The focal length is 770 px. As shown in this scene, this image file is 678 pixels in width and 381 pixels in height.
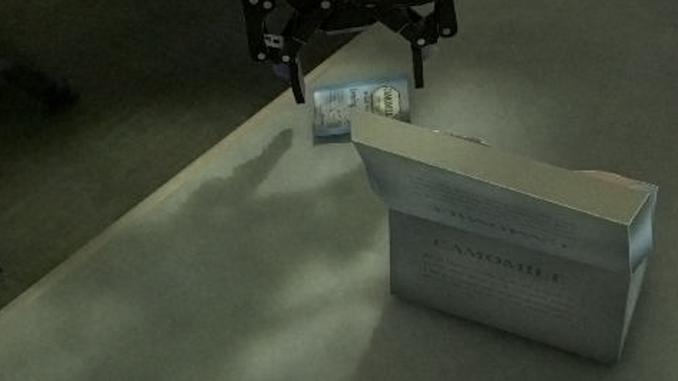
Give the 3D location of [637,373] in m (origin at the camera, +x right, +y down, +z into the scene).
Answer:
(0.162, 0.100, 0.433)

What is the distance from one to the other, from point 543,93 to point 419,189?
26.0cm

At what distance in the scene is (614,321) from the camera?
16.04 inches

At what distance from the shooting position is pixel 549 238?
1.214 ft

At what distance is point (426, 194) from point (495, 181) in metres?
0.057

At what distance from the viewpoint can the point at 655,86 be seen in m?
0.594

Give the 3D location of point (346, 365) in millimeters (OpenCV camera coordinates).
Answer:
(4, 104, 456)

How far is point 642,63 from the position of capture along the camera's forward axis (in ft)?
2.017

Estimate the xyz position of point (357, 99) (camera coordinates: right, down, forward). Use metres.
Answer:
(0.015, -0.073, 0.622)

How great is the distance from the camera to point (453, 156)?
13.50 inches

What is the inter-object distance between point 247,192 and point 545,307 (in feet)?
0.782

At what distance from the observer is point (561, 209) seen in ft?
1.077

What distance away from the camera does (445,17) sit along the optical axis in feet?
1.787

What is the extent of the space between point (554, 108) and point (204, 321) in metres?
0.305

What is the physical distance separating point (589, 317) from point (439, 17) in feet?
0.777

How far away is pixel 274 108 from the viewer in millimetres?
635

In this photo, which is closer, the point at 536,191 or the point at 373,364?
the point at 536,191

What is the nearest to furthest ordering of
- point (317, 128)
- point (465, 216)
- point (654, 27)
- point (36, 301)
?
point (465, 216), point (36, 301), point (317, 128), point (654, 27)

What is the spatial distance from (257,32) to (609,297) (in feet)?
0.980

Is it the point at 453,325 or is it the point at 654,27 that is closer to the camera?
the point at 453,325

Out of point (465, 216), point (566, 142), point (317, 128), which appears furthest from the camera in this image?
point (317, 128)

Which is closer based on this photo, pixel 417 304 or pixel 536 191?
pixel 536 191

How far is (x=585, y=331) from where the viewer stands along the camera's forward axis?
0.425 meters
